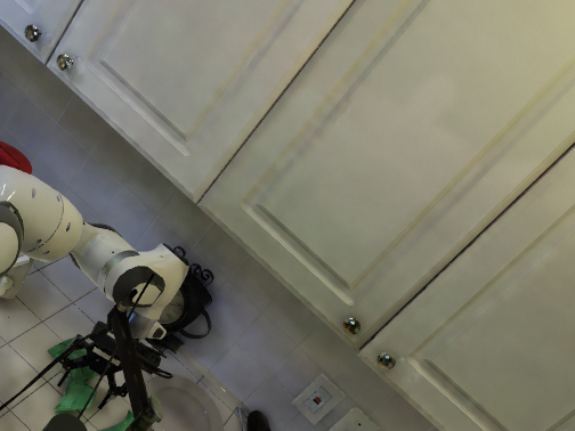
### what is distance of the green packet @ (71, 398) to the camera
Answer in cm. Return JSON.
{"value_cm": 130.2}

### Please determine whether point (309, 343) is closer to the camera than point (281, 211). Return JSON.
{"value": false}

### Taking 90 cm as the threshold, is point (382, 265) beyond it from the camera? Return JSON.
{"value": true}

